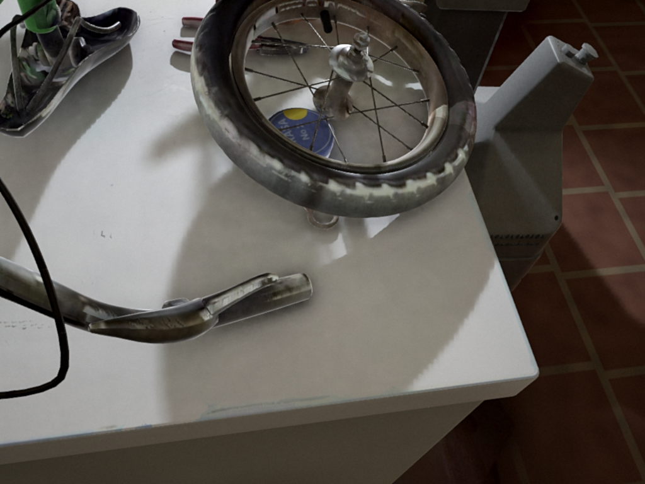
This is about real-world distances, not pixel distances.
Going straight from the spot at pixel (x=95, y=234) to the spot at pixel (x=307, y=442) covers 29.4 cm.
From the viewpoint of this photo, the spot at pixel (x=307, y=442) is 56.2 cm away.
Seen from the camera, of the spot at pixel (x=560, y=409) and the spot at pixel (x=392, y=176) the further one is the spot at pixel (x=560, y=409).
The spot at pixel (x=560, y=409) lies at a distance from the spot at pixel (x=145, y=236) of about 124.4 cm.
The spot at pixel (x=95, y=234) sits 49.2 cm from the camera.
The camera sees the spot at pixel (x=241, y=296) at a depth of 40.3 cm.
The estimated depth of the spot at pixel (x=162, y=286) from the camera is 46.9 cm.
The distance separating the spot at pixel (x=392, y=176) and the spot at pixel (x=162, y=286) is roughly 22.4 cm.
